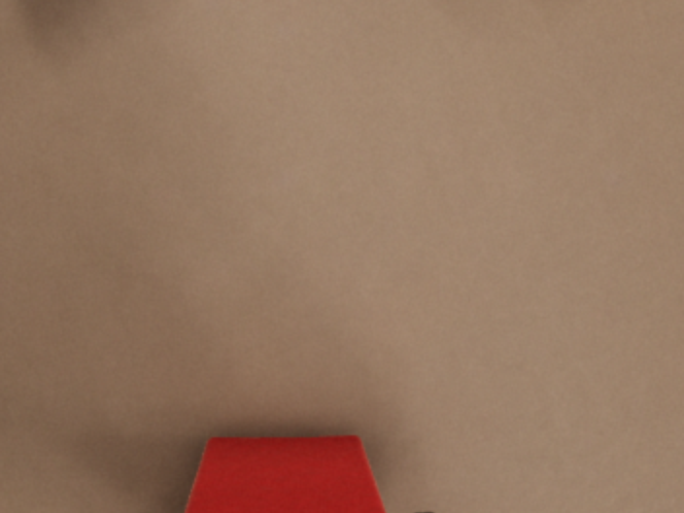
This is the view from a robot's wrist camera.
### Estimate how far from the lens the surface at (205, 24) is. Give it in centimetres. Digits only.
13.7

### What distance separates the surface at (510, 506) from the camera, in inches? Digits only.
6.6

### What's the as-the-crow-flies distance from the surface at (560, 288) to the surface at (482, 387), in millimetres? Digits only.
42

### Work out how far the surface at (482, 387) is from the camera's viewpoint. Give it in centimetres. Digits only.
15.9

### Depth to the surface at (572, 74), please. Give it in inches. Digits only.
6.0

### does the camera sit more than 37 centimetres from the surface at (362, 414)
Nope

